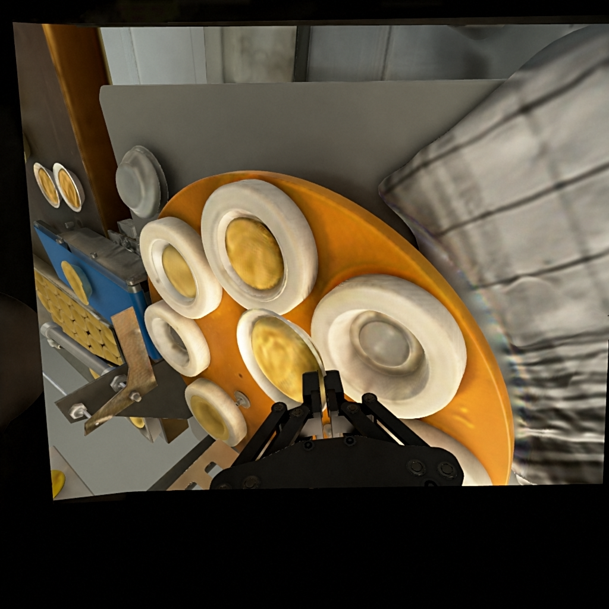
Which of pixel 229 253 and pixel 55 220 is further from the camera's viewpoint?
pixel 55 220

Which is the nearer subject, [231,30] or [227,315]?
[227,315]

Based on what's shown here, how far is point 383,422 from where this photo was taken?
0.138 m

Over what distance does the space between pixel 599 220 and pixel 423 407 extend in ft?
0.457

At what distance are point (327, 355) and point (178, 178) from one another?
0.275 m

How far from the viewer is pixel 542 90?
15.7 cm

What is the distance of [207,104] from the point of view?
0.964ft

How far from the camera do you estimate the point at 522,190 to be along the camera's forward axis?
178 millimetres

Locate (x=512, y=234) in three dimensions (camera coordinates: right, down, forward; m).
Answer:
(0.125, -0.042, 0.191)

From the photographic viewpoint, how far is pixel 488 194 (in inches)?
7.43

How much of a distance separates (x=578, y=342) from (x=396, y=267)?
12.1cm

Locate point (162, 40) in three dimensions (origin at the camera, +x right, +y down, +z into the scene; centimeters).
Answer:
(-58.6, -109.2, 131.9)

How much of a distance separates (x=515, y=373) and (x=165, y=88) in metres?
0.399

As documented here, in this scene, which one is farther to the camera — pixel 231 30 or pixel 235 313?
pixel 231 30

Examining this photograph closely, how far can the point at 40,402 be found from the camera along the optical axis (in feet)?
0.044

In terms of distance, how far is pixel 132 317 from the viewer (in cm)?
37.8

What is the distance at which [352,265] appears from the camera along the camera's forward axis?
210 mm
